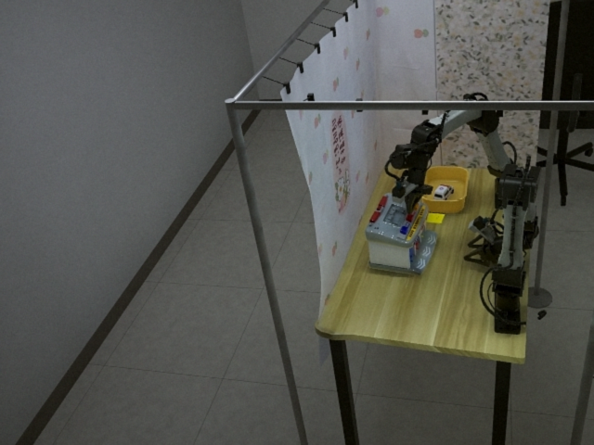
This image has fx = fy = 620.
**Check whether the point at column 93, row 186 lies at a greater depth than the point at column 329, row 321. Write 1 for yes and 0 for no.**
1

**Under 1m from the camera, the toy garage @ column 406, row 232? Write 1 for yes and 0 for no.**
0

**Which is closest to the camera between the point at column 44, row 210 and the point at column 445, row 309?**
the point at column 445, row 309

**please estimate depth for the point at column 500, row 401
A rough figure will do.**
1.8m

